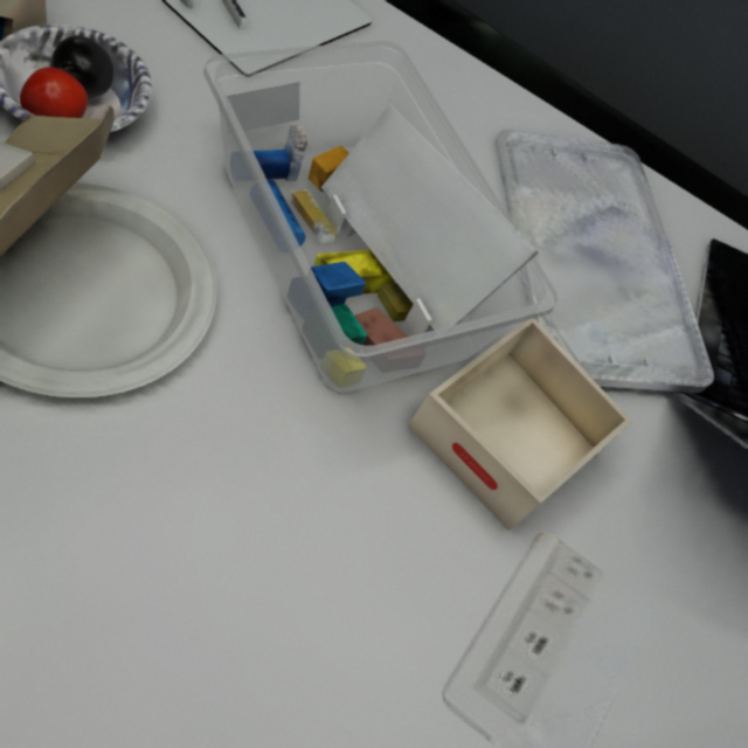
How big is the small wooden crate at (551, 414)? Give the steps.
Actual size ≈ 15.0 cm
Opposite edges: (458, 477), (577, 363)
Apparent size = √((577 - 458)² + (477 - 363)²) = 165 px
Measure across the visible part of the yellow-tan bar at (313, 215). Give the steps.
Actual size ≈ 6.4 cm
Opposite edges: (295, 190), (332, 241)
Apparent size = √((332 - 295)² + (241 - 190)²) = 63 px
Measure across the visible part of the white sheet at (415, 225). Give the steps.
Actual size ≈ 10.9 cm
Opposite edges: (379, 261), (465, 178)
Apparent size = √((465 - 379)² + (261 - 178)²) = 120 px
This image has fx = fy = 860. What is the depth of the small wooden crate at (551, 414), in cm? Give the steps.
Depth = focal length × actual size / apparent size = 860 × 15.0 / 165 = 78.2 cm
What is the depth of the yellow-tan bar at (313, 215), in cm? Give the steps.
Depth = focal length × actual size / apparent size = 860 × 6.4 / 63 = 87.4 cm
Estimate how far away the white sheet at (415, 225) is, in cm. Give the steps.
Depth = focal length × actual size / apparent size = 860 × 10.9 / 120 = 78.1 cm
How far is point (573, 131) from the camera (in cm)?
104.7
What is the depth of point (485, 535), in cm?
73.0
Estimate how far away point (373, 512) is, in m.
0.715
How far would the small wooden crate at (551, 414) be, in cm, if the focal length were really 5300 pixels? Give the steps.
Depth = focal length × actual size / apparent size = 5300 × 15.0 / 165 = 481.8 cm
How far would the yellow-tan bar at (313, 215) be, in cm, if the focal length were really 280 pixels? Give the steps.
Depth = focal length × actual size / apparent size = 280 × 6.4 / 63 = 28.4 cm
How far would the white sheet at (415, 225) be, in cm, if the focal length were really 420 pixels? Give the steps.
Depth = focal length × actual size / apparent size = 420 × 10.9 / 120 = 38.1 cm
